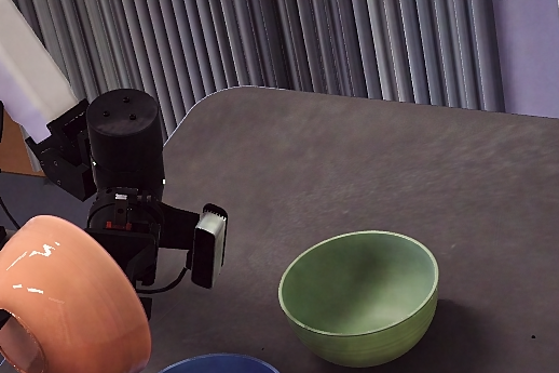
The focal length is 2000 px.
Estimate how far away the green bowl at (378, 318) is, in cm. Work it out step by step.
Real size ≈ 14.7 cm
Edge pixels: (279, 298), (437, 298)
Size in pixels = 437 − 279 = 158 px
Distance = focal length × real size ÷ size in pixels = 2000 × 14.7 ÷ 158 = 186.1 cm
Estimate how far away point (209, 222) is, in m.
1.705
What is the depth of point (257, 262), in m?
1.984
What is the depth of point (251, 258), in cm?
198.9
